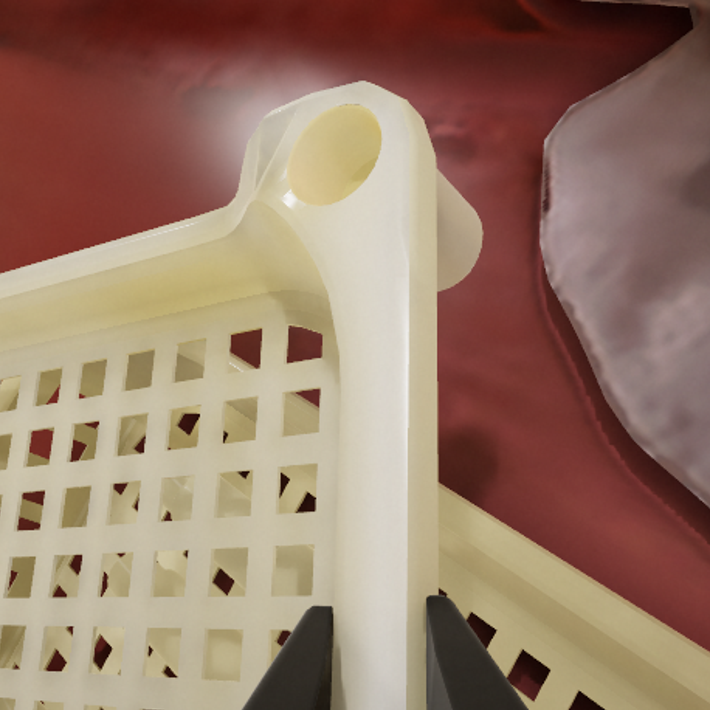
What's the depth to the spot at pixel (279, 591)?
I'd estimate 213 mm.

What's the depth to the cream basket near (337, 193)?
I'd estimate 146 mm.

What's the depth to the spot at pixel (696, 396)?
I'd estimate 193 mm.

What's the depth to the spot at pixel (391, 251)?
I'd estimate 119 mm.

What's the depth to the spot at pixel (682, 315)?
I'd estimate 200 mm.

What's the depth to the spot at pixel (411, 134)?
I'd estimate 125 mm.

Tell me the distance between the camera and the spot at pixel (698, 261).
I'd estimate 202 mm.

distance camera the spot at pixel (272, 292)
180 mm.

